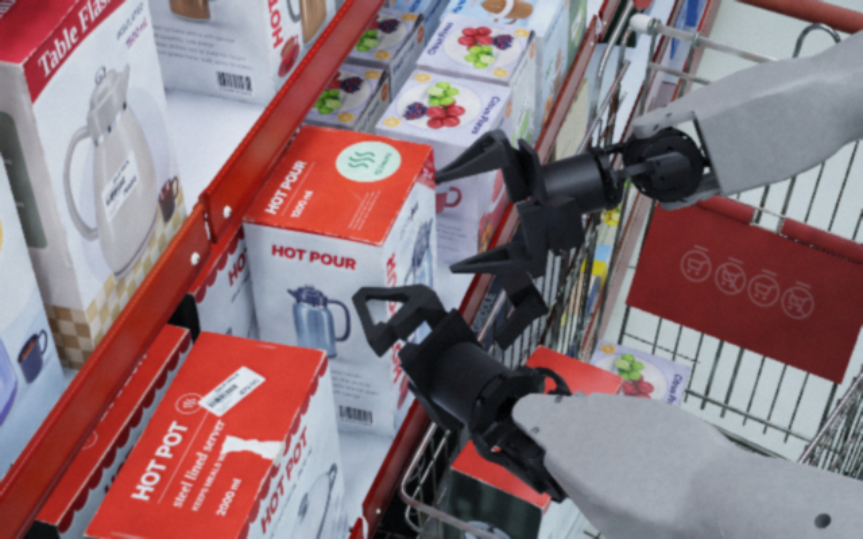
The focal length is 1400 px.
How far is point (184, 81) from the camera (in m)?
1.195
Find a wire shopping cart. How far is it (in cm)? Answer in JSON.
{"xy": [813, 333], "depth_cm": 160.9}
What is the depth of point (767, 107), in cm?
126.9
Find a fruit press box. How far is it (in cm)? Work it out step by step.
Location: (506, 47)
Edges: (441, 22), (535, 98)
Size in the image = √((535 - 441)² + (98 - 22)²) = 121 px
Physical size ≈ 13.9 cm
Depth = focal length × physical size / size in the image = 1400 × 13.9 / 121 = 160.8 cm
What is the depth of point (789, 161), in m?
1.287
